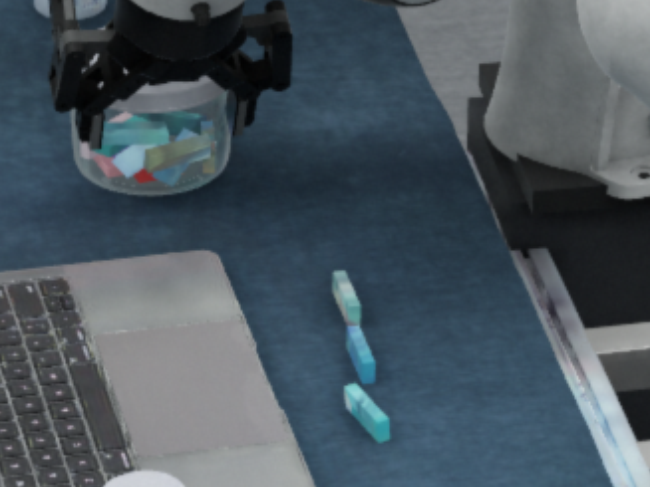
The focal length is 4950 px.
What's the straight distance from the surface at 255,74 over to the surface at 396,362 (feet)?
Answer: 0.7 feet
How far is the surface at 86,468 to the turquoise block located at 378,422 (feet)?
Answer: 0.5 feet
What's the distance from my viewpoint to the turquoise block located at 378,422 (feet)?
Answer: 9.1 feet
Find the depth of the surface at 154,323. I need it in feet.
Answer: 9.4 feet
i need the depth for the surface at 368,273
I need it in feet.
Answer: 9.6 feet
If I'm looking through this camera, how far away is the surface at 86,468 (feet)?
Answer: 9.0 feet
